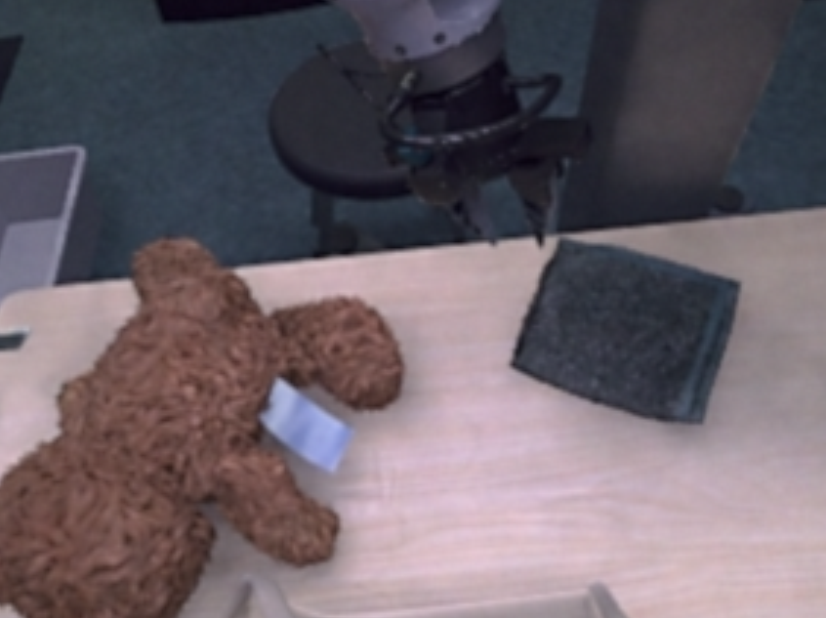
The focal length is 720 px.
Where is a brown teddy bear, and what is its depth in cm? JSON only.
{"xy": [101, 490], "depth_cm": 42.5}
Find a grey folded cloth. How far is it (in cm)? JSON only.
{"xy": [660, 323], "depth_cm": 57.9}
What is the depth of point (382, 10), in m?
0.381
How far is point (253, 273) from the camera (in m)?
0.670
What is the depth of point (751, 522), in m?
0.485
